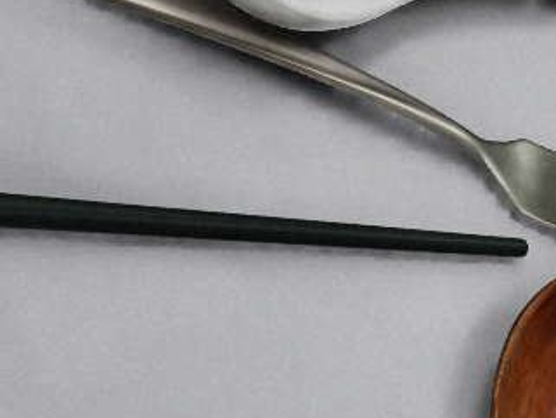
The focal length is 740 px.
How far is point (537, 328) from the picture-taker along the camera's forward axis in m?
0.144

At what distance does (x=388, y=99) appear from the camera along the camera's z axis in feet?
0.524

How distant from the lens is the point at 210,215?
0.134m

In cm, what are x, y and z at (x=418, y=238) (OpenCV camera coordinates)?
(2.9, 0.6, 14.8)

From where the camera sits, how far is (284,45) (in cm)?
15.7

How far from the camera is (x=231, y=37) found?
15.5 cm

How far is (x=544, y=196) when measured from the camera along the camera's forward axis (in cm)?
17.0

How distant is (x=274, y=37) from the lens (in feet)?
0.517

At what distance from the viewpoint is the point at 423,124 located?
16.2 cm

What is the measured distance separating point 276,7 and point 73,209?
0.056 m

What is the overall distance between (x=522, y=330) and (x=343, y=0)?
8.7cm

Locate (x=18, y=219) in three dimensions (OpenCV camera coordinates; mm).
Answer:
(-41, 2, 123)

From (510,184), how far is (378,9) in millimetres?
50

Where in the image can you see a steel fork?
(523, 169)
